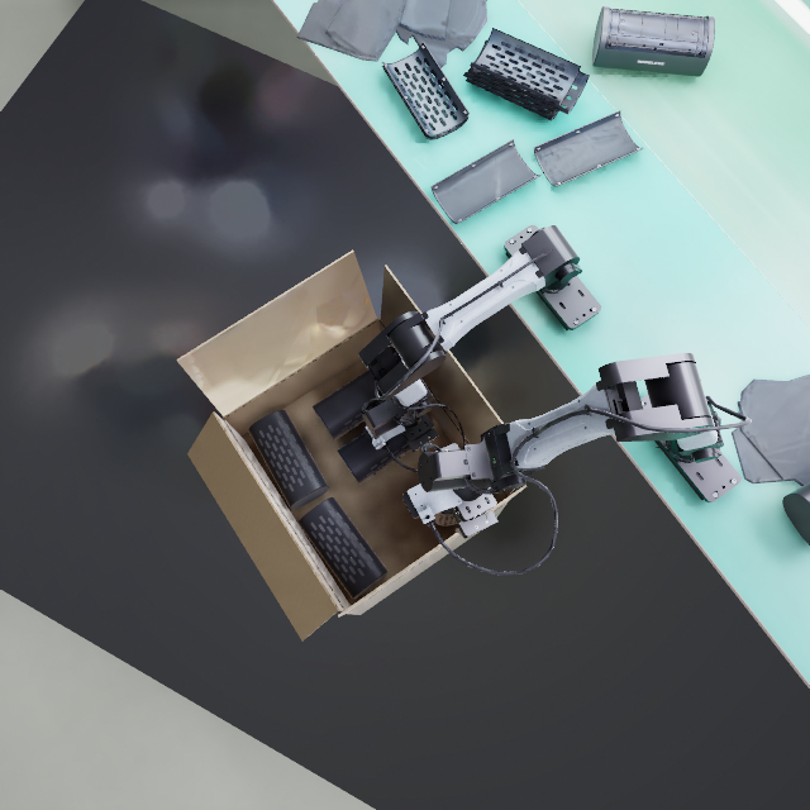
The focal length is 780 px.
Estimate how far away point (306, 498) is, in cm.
171.3
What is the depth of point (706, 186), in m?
1.421
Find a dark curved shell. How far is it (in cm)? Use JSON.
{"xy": [460, 114], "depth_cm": 145.0}
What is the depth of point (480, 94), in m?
1.485
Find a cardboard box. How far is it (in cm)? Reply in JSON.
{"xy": [238, 376], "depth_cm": 159.0}
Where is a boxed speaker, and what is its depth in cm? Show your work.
Position in the image: (281, 461)
Endpoints: (264, 416), (311, 500)
Span in pixels = sqrt((311 - 264)^2 + (500 - 416)^2) = 96 px
Actual span ≈ 21.5 cm
Depth = focal length * actual span / span in pixels = 780 * 21.5 / 96 = 174.7 cm
